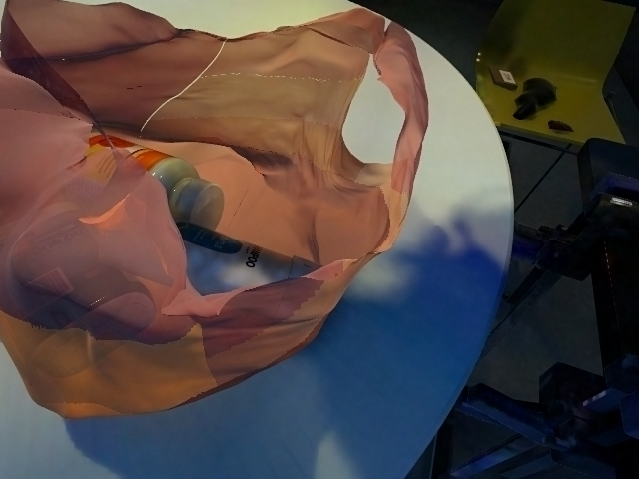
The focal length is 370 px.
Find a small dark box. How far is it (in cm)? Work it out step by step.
Position in the image: (505, 81)
Edge pixels: (490, 74), (515, 81)
Apparent size = sqrt((515 - 490)^2 + (81 - 74)^2) = 26 px
Real size ≈ 8.1 cm
Depth = focal length * real size / apparent size = 370 * 8.1 / 26 = 115.3 cm
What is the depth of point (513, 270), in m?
1.604
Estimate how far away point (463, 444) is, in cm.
115.0
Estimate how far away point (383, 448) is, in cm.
18.5
